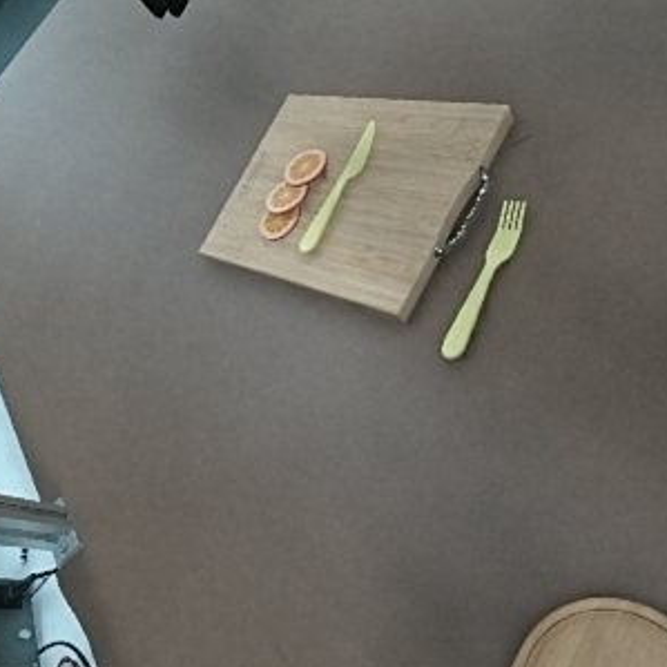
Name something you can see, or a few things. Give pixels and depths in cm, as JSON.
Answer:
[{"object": "toy fork", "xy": [462, 329], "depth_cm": 45.5}, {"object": "wooden cutting board", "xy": [420, 199], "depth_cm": 54.9}]

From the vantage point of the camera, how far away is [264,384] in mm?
578

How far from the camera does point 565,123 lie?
1.696ft

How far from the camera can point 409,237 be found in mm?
533

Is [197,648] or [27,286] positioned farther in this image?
[27,286]

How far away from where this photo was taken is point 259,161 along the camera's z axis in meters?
0.741

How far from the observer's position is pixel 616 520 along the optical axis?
12.14 inches

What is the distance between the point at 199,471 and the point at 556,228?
0.437 metres

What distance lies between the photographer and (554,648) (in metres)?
0.280

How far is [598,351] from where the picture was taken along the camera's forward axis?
38.2 cm

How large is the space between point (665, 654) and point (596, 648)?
1.66 inches

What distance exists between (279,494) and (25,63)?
1347 mm

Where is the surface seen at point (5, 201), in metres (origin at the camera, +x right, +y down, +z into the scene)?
(-0.587, -0.198, 1.204)

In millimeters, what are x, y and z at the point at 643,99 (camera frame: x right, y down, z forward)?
(287, -199, 479)

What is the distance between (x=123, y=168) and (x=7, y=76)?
2.323 feet

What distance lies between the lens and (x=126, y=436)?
670 mm
